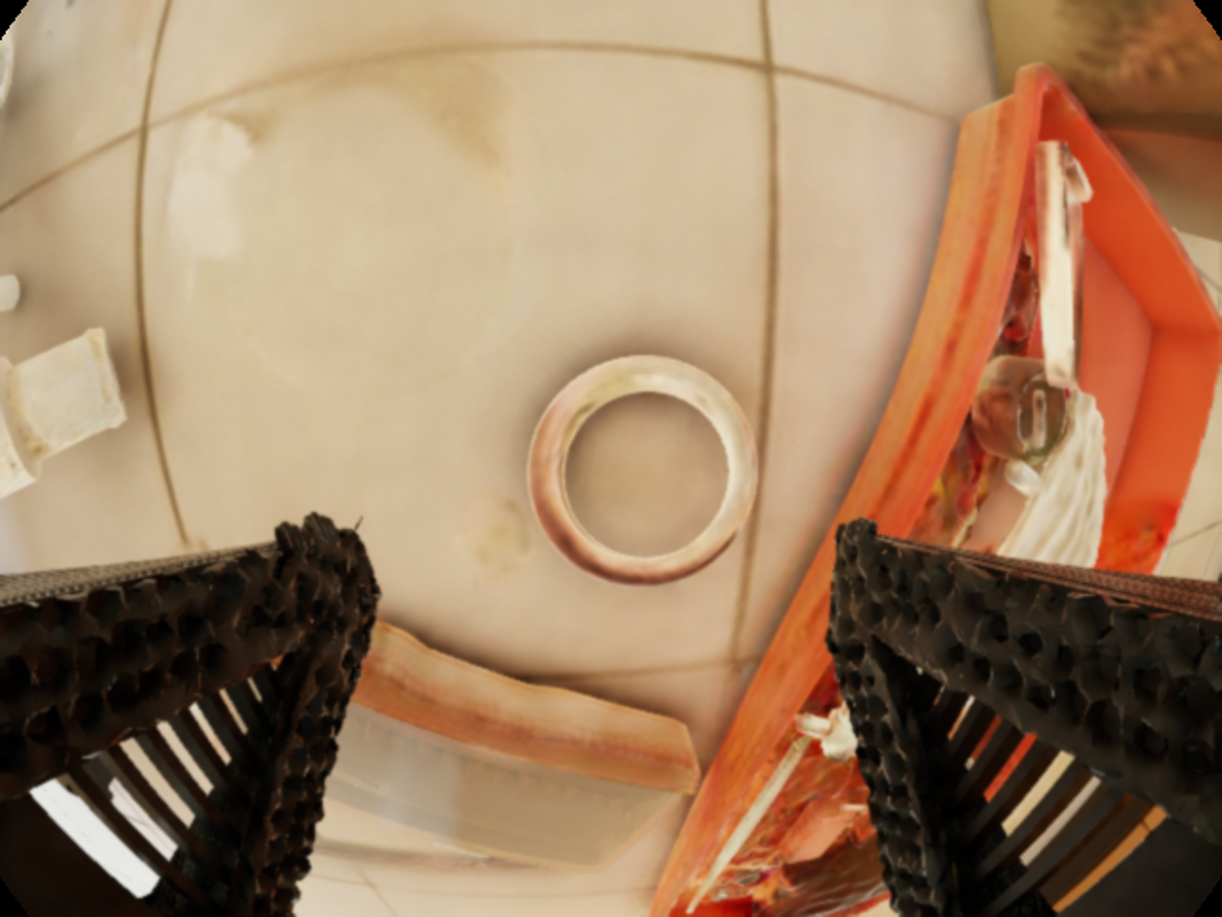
### Is the mottled tape ring small enough across to fit a 0.04 m opening? Reply YES or NO.
NO

### distance camera the grey rectangular box at pixel [432, 761]
Close to 0.144 m.

### depth of the mottled tape ring
0.122 m.

